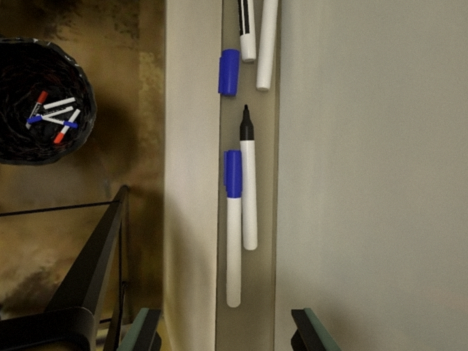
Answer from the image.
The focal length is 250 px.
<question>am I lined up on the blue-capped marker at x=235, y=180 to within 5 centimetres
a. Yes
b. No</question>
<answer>b</answer>
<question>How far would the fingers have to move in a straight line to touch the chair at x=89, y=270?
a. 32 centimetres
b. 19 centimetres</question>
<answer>a</answer>
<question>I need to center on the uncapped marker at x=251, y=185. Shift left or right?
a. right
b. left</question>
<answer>a</answer>
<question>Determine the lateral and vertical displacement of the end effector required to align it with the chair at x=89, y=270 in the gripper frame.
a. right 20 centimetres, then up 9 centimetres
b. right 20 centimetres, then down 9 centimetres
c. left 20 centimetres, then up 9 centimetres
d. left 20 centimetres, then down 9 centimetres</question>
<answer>d</answer>
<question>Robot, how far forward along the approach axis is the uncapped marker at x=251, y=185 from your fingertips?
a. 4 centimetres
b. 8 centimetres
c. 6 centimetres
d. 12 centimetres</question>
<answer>c</answer>
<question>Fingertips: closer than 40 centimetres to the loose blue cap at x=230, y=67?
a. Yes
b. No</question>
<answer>a</answer>
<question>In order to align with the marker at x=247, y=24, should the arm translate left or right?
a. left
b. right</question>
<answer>b</answer>
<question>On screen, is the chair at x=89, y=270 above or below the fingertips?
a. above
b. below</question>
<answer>a</answer>
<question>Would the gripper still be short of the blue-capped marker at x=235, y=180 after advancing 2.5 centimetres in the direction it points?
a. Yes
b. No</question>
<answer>a</answer>
